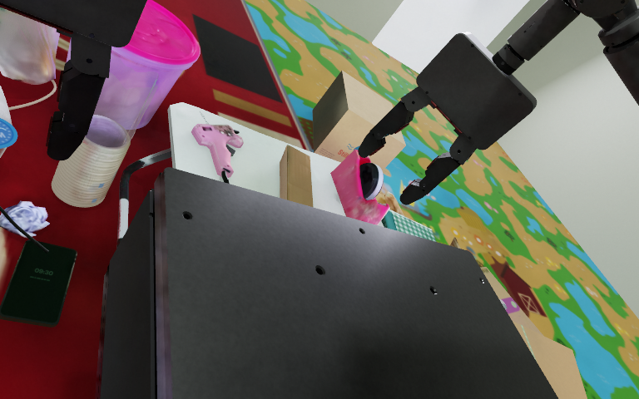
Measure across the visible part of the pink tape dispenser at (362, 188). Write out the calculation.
Physical size ≈ 11.0 cm
Endpoints: (339, 197), (383, 181)
Size in pixels = √((383 − 339)² + (197 − 181)²) = 47 px
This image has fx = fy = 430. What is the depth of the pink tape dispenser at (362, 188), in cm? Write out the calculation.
Distance from the camera = focal length × physical size / size in pixels = 430 × 11.0 / 47 = 100.6 cm
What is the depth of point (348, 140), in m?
1.506
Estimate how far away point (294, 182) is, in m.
0.829
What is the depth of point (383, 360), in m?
0.417
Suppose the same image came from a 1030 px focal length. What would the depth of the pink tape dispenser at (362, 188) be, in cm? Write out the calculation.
Distance from the camera = focal length × physical size / size in pixels = 1030 × 11.0 / 47 = 241.1 cm
